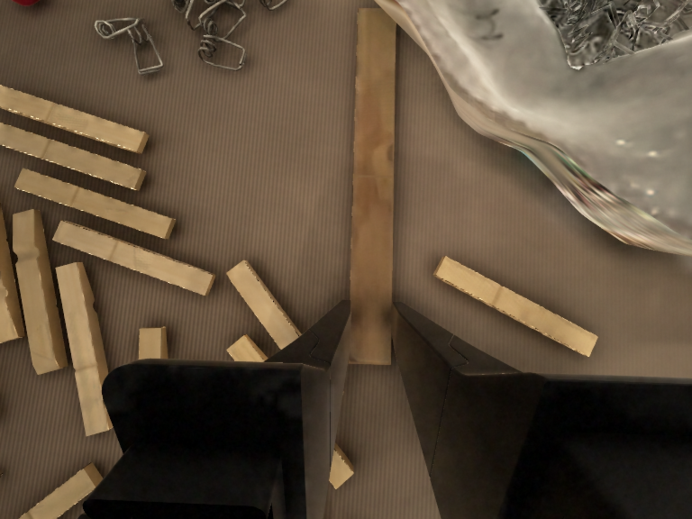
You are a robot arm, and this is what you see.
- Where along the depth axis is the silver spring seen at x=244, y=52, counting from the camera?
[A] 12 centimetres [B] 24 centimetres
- A
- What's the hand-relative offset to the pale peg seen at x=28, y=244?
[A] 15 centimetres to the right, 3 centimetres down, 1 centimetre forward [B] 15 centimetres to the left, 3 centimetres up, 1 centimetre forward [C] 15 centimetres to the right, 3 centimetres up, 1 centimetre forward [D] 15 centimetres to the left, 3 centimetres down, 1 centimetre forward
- B
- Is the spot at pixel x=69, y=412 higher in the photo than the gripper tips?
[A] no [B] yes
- A
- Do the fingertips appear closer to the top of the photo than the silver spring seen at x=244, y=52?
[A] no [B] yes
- A
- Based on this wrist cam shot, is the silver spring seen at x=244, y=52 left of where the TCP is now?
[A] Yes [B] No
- A
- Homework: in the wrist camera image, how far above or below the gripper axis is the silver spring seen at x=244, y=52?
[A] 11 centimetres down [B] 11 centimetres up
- B
